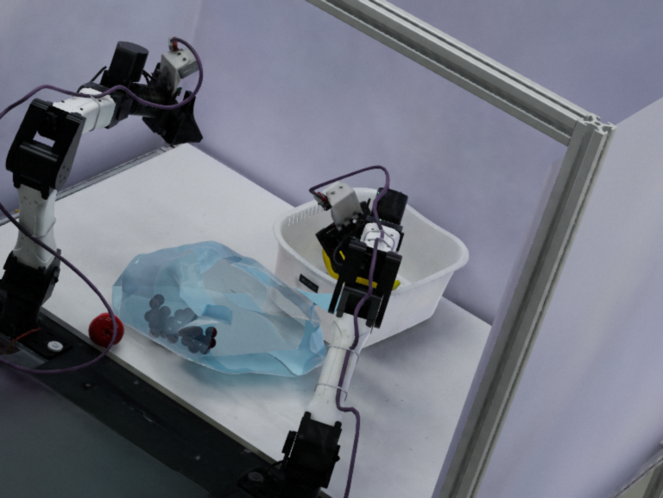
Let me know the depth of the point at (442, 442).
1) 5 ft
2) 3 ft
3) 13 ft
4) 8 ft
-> 3
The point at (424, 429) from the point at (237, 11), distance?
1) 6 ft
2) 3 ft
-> 2
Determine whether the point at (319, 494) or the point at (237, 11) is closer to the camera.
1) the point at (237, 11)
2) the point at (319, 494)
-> 2
